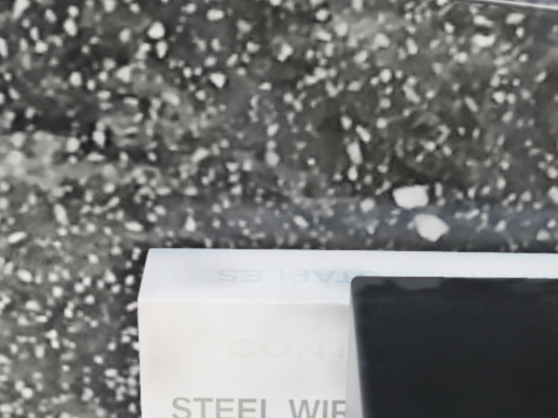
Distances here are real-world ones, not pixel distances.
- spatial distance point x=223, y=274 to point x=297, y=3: 0.049 m.
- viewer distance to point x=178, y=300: 0.197 m.
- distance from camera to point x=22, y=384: 0.229 m.
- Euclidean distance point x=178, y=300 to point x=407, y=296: 0.044 m.
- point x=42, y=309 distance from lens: 0.222 m.
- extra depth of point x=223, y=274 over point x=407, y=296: 0.035 m.
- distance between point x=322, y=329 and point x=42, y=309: 0.058 m.
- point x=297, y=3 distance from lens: 0.199 m.
